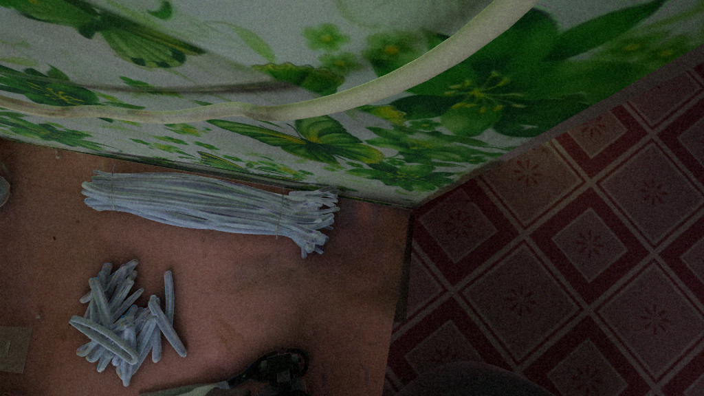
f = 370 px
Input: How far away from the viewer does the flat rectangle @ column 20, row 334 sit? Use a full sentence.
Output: The depth of the flat rectangle @ column 20, row 334 is 469 millimeters.
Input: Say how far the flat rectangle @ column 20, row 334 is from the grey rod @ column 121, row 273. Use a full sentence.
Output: The actual distance between the flat rectangle @ column 20, row 334 and the grey rod @ column 121, row 273 is close to 143 millimeters.
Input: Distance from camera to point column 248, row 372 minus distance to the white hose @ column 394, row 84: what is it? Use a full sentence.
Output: Seen from the camera, point column 248, row 372 lies further off than the white hose @ column 394, row 84 by about 344 millimeters.
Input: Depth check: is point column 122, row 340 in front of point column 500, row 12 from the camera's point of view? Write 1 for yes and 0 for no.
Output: 0
